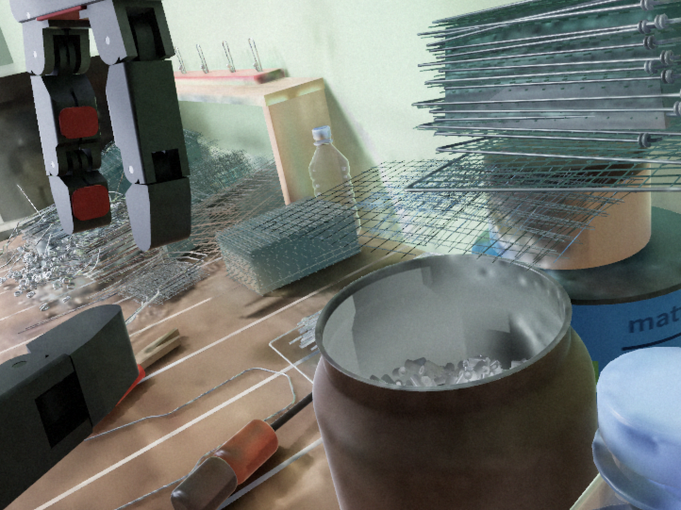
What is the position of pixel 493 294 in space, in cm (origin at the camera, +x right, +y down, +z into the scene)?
(8.9, 2.3, 35.8)

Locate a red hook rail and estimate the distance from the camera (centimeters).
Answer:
(185, 79), 93.8 centimeters

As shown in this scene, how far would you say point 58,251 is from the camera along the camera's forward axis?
77.0 centimetres

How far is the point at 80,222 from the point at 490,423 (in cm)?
43.6

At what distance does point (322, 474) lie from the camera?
1.331 feet

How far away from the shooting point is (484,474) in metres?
0.254

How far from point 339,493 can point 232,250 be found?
39.3 centimetres

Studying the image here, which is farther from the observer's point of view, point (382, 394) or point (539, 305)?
point (539, 305)

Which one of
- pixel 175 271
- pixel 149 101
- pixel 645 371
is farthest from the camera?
pixel 175 271

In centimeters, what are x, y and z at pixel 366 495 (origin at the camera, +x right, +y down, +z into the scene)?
(1.2, 10.8, 28.3)

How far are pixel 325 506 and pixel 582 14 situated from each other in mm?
314

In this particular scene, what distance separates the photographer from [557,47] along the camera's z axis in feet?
1.044

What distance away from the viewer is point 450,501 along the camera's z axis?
0.261 m

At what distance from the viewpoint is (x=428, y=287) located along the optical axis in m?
0.365

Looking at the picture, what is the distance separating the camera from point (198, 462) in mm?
435

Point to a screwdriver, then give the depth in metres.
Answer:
(198,497), 0.378 metres

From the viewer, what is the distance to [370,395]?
0.869 feet

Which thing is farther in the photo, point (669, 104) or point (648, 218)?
point (648, 218)

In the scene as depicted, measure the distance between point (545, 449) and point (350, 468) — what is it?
8.5 cm
